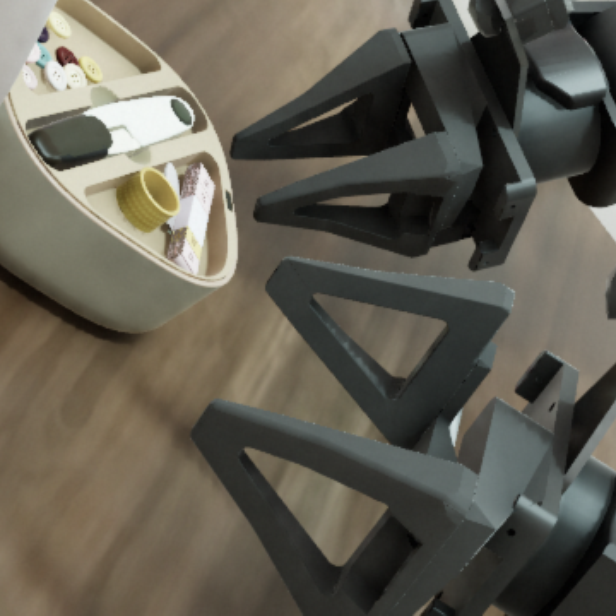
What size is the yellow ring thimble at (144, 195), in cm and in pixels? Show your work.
Physical span: about 1.9 cm
Opposite edges: (131, 177), (164, 222)
Apparent span = sqrt((164 - 131)^2 + (222 - 177)^2) = 56 px
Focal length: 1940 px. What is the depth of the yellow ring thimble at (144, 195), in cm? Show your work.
Depth = focal length * physical span / apparent span = 1940 * 1.9 / 56 = 65.8 cm
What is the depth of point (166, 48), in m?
0.85
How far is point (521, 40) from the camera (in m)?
0.73
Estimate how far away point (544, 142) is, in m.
0.79
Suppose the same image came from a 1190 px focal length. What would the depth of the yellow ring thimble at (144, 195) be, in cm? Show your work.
Depth = focal length * physical span / apparent span = 1190 * 1.9 / 56 = 40.4 cm
